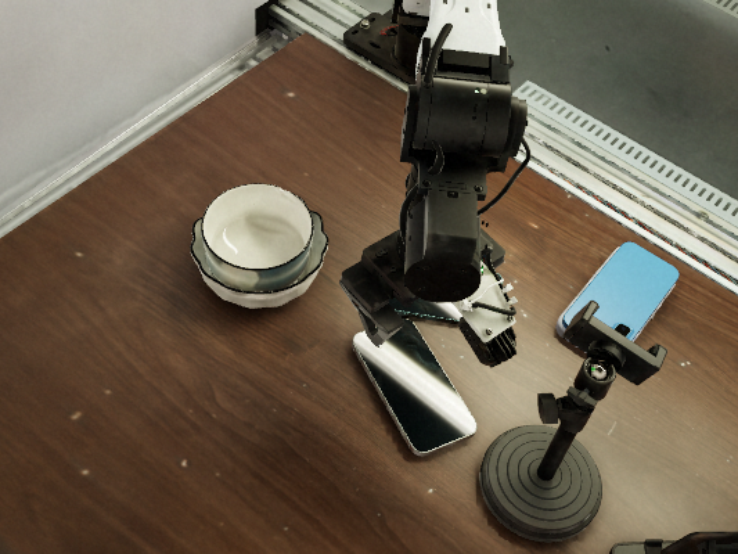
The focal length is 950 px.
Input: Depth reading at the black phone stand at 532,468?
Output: It's roughly 86.4 cm from the lens.
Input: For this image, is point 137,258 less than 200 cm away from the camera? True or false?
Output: true
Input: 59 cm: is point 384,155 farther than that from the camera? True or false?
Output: true
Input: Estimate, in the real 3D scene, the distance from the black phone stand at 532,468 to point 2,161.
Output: Just about 65.0 cm.
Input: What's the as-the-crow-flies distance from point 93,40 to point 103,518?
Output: My estimate is 52.4 cm.
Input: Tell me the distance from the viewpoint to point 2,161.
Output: Depth: 104.0 cm.
